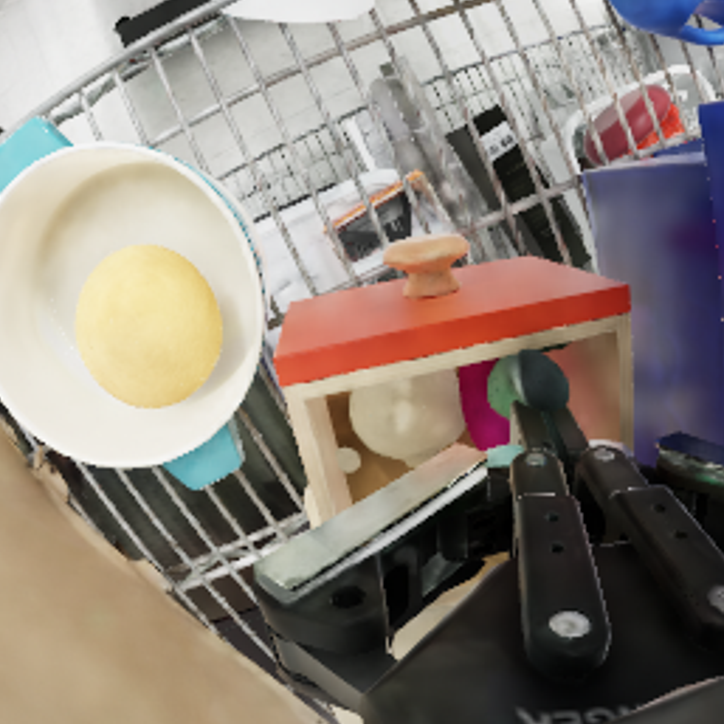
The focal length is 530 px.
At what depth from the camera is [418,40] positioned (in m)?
0.85

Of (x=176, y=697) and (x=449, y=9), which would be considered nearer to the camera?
(x=449, y=9)

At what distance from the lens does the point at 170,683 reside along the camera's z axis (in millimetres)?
251

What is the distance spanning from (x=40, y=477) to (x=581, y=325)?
280 millimetres

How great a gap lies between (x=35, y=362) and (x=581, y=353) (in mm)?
236

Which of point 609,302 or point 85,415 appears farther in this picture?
point 85,415

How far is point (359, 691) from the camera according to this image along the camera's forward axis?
7.2 centimetres

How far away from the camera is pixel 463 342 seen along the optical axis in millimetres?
155

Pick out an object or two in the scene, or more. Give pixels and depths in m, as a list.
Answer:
- yellow ball [133,339]: 0.176 m

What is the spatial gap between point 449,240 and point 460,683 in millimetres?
144

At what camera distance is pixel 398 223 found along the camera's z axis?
59.1 centimetres

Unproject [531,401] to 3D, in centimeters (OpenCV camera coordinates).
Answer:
(5.0, 1.2, 15.1)

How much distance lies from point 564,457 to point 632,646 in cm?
6.8

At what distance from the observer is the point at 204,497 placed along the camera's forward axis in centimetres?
66.2

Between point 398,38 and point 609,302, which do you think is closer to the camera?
point 609,302

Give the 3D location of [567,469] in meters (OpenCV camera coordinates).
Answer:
(0.052, 0.028, 0.126)

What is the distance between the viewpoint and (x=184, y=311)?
0.19m

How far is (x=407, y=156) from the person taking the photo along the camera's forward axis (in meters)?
0.75
